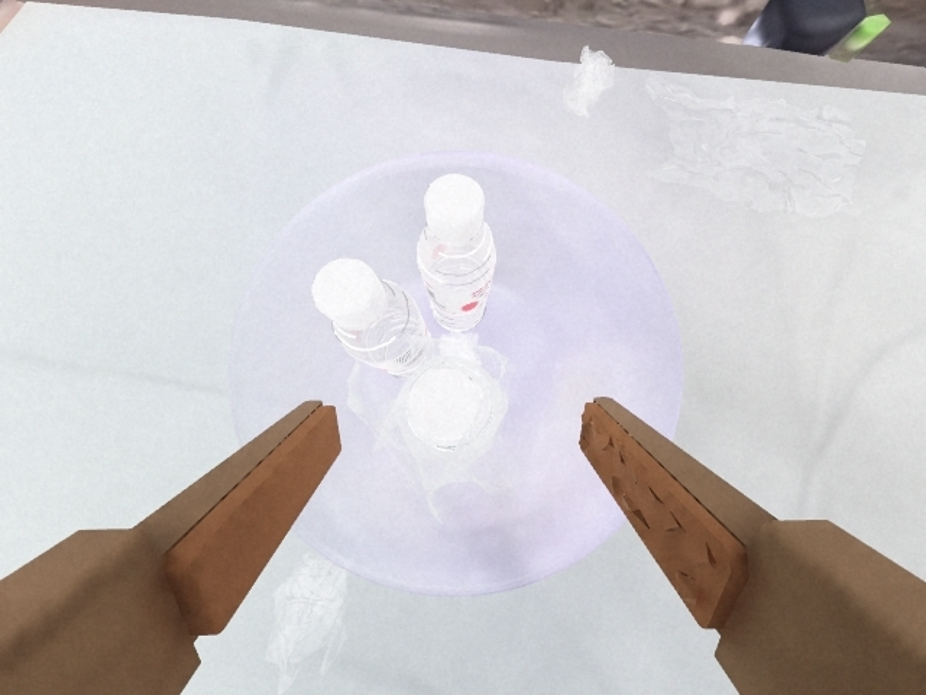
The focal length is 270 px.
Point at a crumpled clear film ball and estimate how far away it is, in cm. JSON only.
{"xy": [294, 636], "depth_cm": 20.8}
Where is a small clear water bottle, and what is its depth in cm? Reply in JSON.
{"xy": [456, 288], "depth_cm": 19.5}
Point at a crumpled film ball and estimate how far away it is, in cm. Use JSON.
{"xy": [588, 73], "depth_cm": 34.0}
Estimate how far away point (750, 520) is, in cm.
3.2
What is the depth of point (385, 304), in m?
0.153
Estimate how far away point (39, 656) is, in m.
0.020
